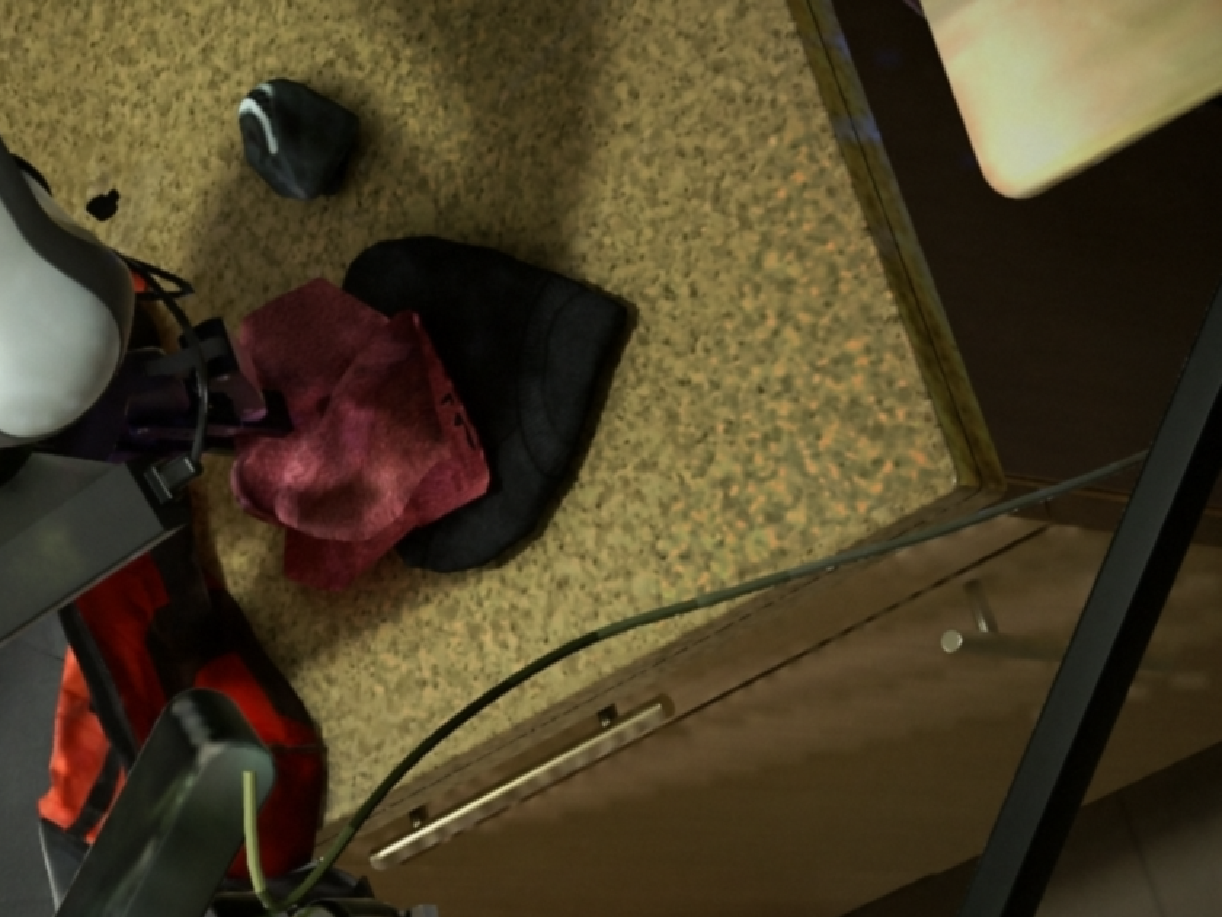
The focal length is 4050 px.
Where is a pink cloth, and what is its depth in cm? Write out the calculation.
Position in the image: (342, 379)
Endpoints: (273, 299), (395, 544)
Apparent size = √((395 - 273)² + (544 - 299)²) = 274 px
Physical size ≈ 13.0 cm
Depth = focal length × physical size / apparent size = 4050 × 13.0 / 274 = 192.2 cm
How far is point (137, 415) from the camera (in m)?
1.804
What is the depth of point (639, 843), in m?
2.286
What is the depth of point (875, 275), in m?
1.779
